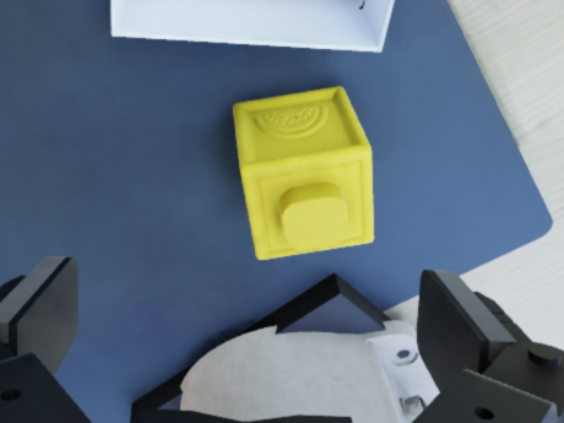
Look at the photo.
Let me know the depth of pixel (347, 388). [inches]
Looks like 13.1 in.
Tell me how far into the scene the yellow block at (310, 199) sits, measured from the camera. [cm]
Looks like 22.4 cm.
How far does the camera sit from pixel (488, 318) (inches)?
Approximately 4.8 in.
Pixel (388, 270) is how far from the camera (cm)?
Somewhere near 34.8 cm.
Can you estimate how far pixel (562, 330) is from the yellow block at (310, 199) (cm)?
My estimate is 26.4 cm.
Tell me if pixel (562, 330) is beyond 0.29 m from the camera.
Yes.
